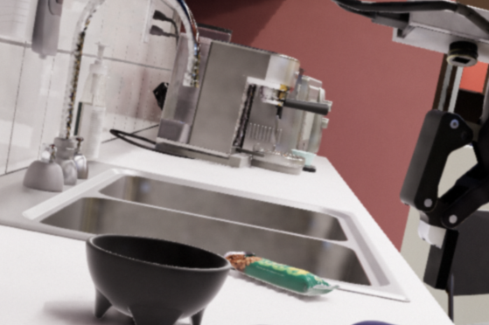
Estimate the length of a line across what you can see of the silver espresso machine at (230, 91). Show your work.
True span ≈ 30.1 cm
Opposite edges: (214, 162), (241, 44)
Span in the image = √((241 − 214)² + (162 − 44)²) = 121 px
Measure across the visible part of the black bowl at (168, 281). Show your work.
True span ≈ 10.1 cm
Opposite edges: (90, 276), (215, 297)
Span in the image = √((215 − 90)² + (297 − 276)²) = 127 px
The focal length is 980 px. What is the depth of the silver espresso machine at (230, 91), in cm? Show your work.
Distance = focal length × true span ÷ span in the image = 980 × 30.1 ÷ 121 = 243.8 cm
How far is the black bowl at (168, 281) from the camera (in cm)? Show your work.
Distance = focal length × true span ÷ span in the image = 980 × 10.1 ÷ 127 = 77.9 cm
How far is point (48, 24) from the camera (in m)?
1.140
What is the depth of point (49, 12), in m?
1.137
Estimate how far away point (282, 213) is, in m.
1.938
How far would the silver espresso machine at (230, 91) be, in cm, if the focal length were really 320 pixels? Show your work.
Distance = focal length × true span ÷ span in the image = 320 × 30.1 ÷ 121 = 79.6 cm
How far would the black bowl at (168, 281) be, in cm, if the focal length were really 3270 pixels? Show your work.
Distance = focal length × true span ÷ span in the image = 3270 × 10.1 ÷ 127 = 260.1 cm
